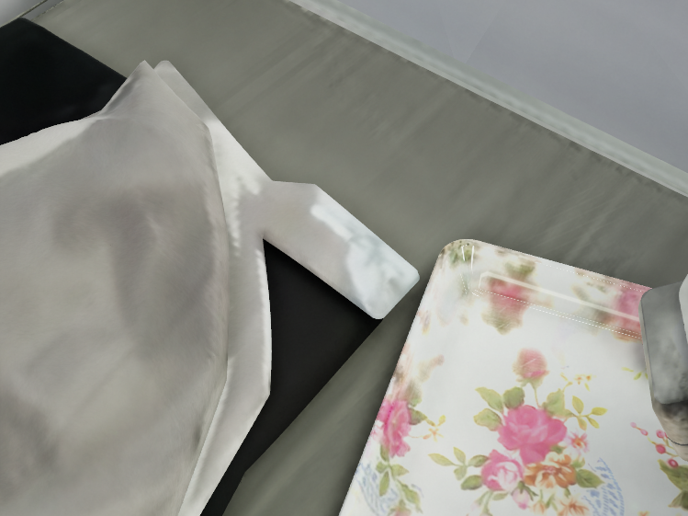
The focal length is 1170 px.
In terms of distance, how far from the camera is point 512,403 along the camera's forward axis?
44.5 cm

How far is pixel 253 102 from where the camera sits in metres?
0.559

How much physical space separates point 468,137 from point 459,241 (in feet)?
0.287

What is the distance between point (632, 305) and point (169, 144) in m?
0.196

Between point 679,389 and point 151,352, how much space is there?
0.589 feet

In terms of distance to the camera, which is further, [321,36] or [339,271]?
[321,36]

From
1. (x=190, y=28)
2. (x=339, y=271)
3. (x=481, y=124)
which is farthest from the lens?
(x=190, y=28)

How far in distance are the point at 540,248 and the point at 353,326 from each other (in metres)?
0.098

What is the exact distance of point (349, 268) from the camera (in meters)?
0.462

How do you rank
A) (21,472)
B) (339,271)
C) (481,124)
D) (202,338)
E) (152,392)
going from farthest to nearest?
1. (481,124)
2. (339,271)
3. (202,338)
4. (152,392)
5. (21,472)

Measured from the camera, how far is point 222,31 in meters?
0.594

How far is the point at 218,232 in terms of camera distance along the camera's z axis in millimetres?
454

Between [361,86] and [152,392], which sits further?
[361,86]

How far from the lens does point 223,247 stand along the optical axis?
0.453 m

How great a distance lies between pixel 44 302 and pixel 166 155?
8.7 cm

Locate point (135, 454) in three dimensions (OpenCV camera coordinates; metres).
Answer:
(-0.066, 0.062, 0.371)

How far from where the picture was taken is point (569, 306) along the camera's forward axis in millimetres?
473

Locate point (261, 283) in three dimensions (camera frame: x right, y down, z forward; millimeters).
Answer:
(-32, 10, 456)

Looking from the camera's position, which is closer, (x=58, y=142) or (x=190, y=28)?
(x=58, y=142)

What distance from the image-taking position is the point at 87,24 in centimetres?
59.3

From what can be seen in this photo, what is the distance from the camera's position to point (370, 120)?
0.554 m

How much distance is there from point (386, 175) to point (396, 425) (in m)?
0.145

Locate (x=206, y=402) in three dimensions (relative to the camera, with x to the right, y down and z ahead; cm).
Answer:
(-4.7, 5.0, 40.1)
